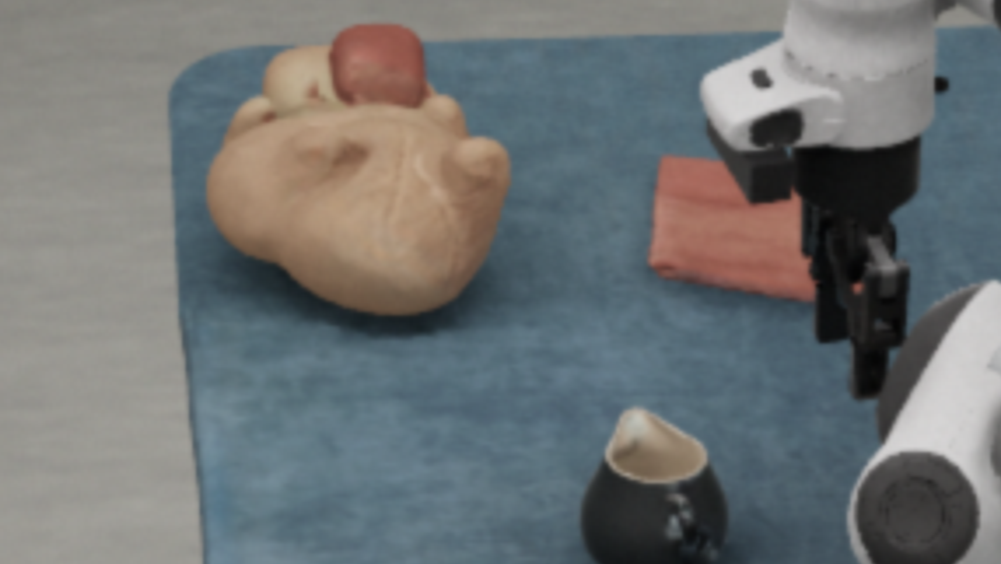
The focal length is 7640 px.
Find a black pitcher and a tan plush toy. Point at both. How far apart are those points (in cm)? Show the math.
Black pitcher: pixel (684, 530), depth ~ 453.8 cm
Tan plush toy: pixel (281, 183), depth ~ 481.1 cm
Difference across the image ~ 33.3 cm
Depth difference = 481.1 - 453.8 = 27.3 cm
Total distance = sqrt(difference across the image**2 + depth difference**2) = sqrt(33.3**2 + 27.3**2) = 43.1 cm
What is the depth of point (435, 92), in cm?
494.5
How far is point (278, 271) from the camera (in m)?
4.90
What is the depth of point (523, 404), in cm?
477.1
